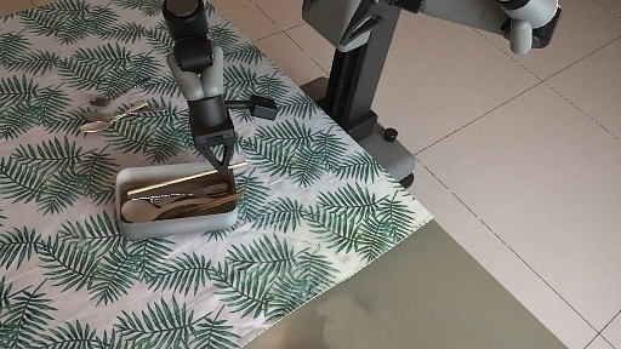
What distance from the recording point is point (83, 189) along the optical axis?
1.025 metres

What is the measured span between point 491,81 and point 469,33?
322mm

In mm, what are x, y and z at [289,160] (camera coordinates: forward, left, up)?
(1138, 45, 30)

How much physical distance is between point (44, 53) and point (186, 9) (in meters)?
0.609

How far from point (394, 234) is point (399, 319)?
17.6 cm

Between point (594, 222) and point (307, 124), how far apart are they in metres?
1.209

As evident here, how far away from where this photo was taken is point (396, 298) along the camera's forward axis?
3.197 feet

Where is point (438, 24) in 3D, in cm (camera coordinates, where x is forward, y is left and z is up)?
(244.5, -58.5, 68.5)

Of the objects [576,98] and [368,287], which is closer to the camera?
[368,287]

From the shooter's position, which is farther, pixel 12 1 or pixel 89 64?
pixel 12 1

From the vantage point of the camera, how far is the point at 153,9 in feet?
4.556

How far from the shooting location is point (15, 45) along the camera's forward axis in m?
1.236

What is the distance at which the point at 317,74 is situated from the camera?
6.955 ft

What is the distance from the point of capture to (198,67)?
2.679ft

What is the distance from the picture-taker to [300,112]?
4.040ft

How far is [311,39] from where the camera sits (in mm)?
2251

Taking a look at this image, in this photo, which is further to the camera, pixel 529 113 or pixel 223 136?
pixel 529 113
